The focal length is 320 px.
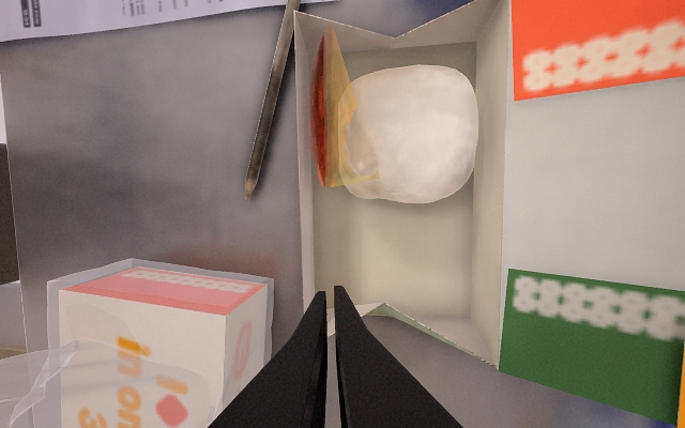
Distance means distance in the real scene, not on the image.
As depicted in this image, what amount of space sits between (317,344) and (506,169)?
0.368 ft

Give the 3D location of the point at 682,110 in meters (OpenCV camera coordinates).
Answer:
(0.114, -0.035, 0.107)

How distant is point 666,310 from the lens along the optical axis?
11.3 centimetres

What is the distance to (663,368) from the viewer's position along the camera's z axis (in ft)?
0.379

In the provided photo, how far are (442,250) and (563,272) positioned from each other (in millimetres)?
76

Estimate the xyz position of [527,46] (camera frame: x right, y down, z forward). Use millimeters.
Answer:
(76, -69, 131)

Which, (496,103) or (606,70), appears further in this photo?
(496,103)

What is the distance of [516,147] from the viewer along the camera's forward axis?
0.451ft

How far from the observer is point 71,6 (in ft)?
0.747

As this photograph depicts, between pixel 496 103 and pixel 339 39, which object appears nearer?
pixel 496 103

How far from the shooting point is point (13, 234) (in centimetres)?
37.8

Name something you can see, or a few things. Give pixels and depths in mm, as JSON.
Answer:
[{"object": "dark pencil", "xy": [273, 91], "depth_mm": 203}, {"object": "sauce packet", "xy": [333, 93], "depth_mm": 167}]

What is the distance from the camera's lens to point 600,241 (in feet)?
0.404

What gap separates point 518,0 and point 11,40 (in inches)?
13.22

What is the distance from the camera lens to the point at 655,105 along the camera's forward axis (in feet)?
0.364

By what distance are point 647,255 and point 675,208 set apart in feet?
0.061

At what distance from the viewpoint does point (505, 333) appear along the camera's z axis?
0.479ft

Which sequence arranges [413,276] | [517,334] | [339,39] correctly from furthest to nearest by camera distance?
[413,276], [339,39], [517,334]
